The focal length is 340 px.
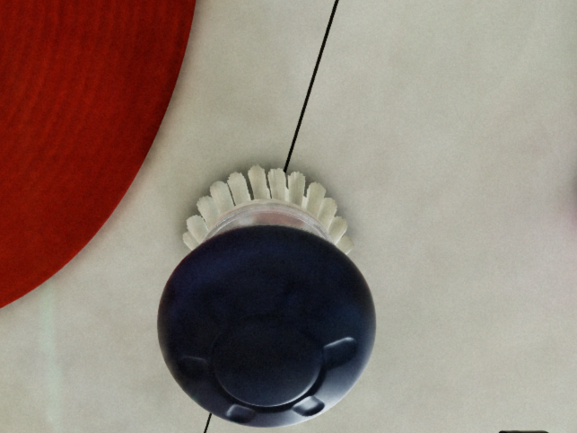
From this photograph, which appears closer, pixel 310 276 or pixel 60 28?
pixel 310 276

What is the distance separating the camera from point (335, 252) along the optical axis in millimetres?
84

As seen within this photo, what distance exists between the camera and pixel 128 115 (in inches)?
5.32

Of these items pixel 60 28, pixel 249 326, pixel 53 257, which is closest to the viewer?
pixel 249 326

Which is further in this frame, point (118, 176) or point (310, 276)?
point (118, 176)

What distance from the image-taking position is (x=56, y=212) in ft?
0.47

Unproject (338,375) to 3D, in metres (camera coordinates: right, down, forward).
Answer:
(0.012, 0.038, 0.081)

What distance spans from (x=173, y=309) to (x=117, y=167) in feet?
0.28

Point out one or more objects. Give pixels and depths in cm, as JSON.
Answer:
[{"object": "dish brush", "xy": [306, 330], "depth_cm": 7.6}]

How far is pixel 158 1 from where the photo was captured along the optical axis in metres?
0.13

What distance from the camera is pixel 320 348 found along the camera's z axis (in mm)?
78

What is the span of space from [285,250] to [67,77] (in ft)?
0.38

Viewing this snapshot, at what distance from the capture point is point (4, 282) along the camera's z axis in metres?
0.15

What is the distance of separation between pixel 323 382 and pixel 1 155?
152mm

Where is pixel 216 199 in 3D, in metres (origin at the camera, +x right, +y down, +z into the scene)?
(-0.029, -0.006, 0.136)

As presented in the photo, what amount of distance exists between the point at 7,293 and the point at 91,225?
54 millimetres

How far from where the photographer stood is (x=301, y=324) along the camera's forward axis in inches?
3.00

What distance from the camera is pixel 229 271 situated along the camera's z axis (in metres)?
0.08
